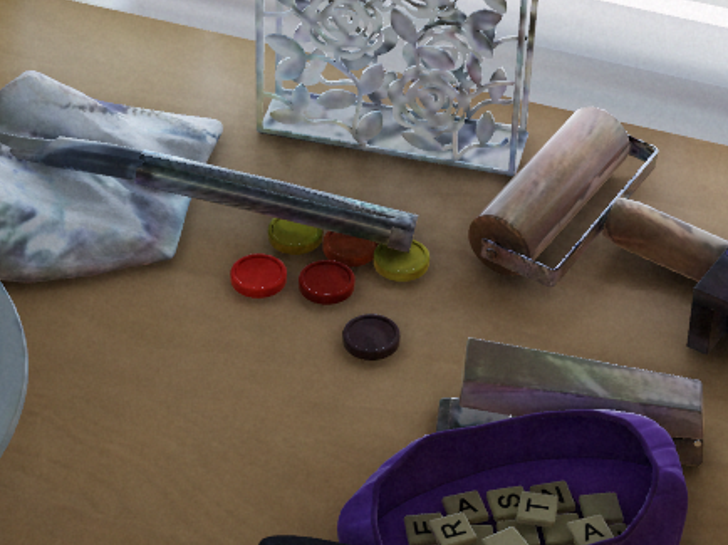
Prompt: Could you estimate how far the tile at <472, 507> is from the camera?
Response: 4.4 feet.

Prompt: Give me the range from the camera to the spot at pixel <311, 374>.
Response: 4.8 feet.

Prompt: Tell me the distance from the viewpoint to the spot at pixel <286, 326>.
Response: 4.9 feet.

Prompt: What distance separates the metal rose napkin holder at <339, 128> from the camera?
Response: 5.3 feet.

Prompt: How far is the spot at pixel <286, 326> to the spot at pixel <577, 326>?
Response: 0.5 feet.

